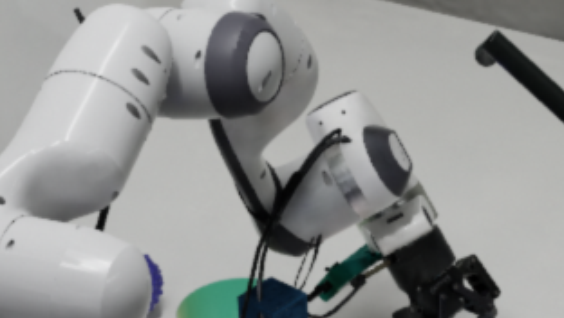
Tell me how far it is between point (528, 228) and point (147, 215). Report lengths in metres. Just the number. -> 0.49
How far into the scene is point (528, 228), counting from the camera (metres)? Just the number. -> 3.55
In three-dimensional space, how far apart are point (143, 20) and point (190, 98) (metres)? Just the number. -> 0.10
